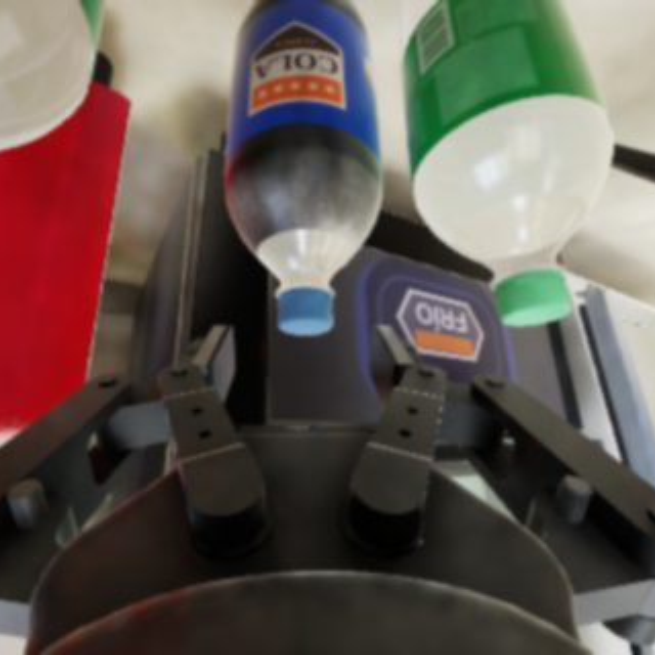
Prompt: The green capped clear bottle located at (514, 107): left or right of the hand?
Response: My answer: right.

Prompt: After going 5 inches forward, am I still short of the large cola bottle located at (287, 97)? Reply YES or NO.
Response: NO

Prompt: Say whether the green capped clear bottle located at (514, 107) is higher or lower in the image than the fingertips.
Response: In the image, the green capped clear bottle located at (514, 107) appears higher than the fingertips.

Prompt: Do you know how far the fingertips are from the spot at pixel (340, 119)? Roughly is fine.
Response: 5 inches away.

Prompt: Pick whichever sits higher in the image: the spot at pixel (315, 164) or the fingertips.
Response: The spot at pixel (315, 164) is higher in the image.

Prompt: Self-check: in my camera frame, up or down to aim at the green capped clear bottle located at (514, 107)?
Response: Needs to go up.

